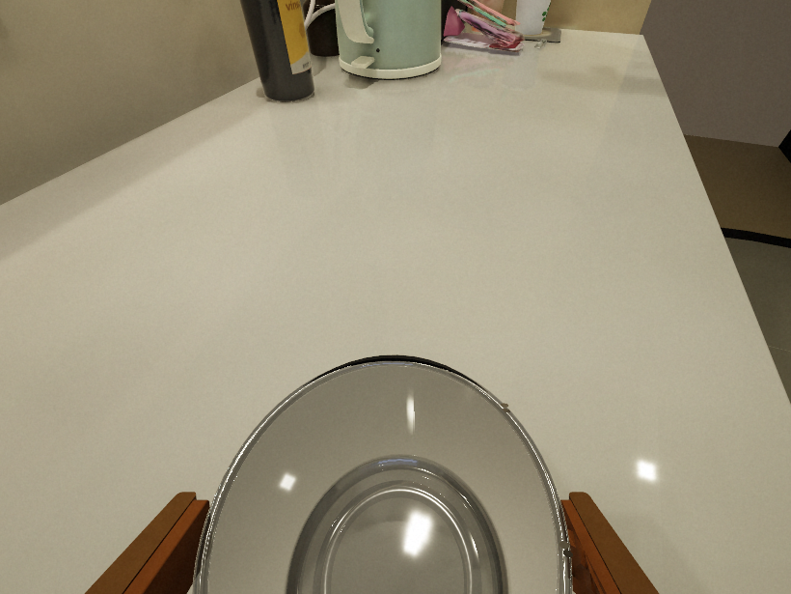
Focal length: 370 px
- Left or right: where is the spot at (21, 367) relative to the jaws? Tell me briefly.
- Going by the photo, left.
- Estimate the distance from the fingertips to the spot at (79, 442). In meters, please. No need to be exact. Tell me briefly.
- approx 0.17 m
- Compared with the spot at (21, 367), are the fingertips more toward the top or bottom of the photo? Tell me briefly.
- The fingertips are nearer the bottom of the photo than the spot at (21, 367).
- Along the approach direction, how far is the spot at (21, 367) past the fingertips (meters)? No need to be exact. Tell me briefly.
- 0.11 m.
